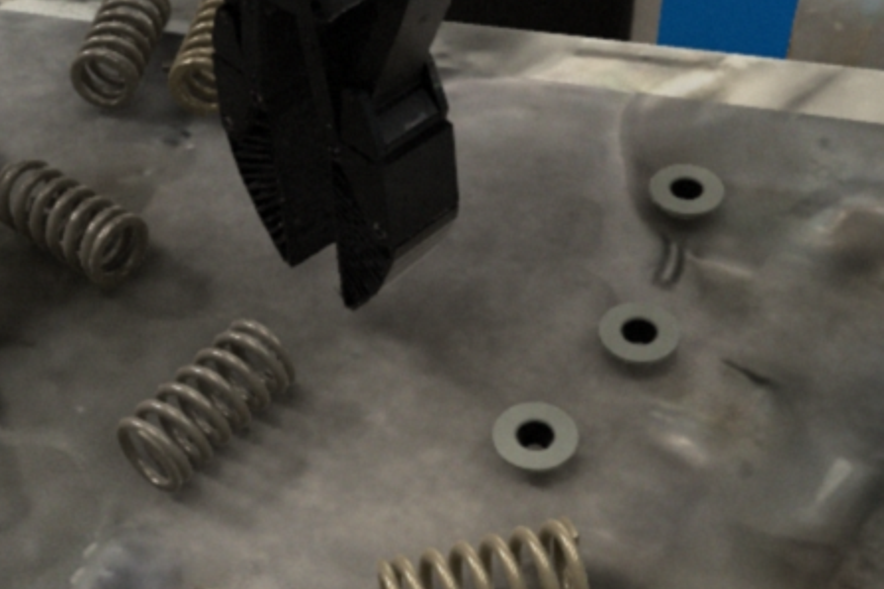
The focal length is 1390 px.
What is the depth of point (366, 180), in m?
0.373
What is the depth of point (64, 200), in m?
0.458
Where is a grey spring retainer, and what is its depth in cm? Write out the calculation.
Location: (629, 321)
Edges: (599, 334), (680, 334)
Size in pixels = 680 − 599 = 81 px
Actual size ≈ 2.5 cm
Depth = focal length × actual size ÷ size in pixels = 1390 × 2.5 ÷ 81 = 42.9 cm
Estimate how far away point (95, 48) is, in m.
0.513
